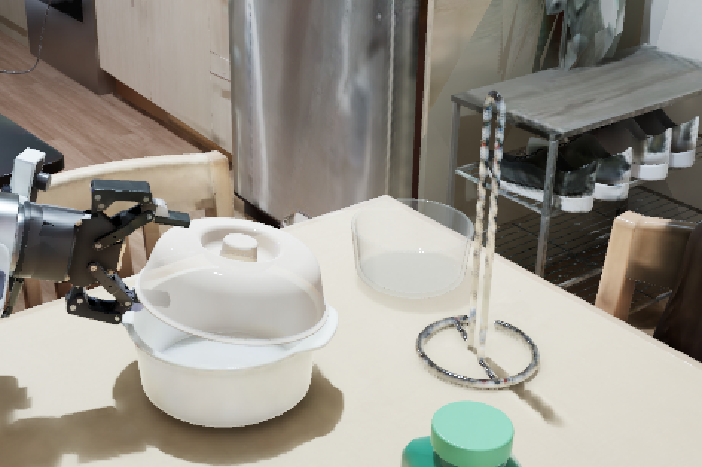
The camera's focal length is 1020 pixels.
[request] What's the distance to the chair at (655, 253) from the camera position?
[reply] 4 ft
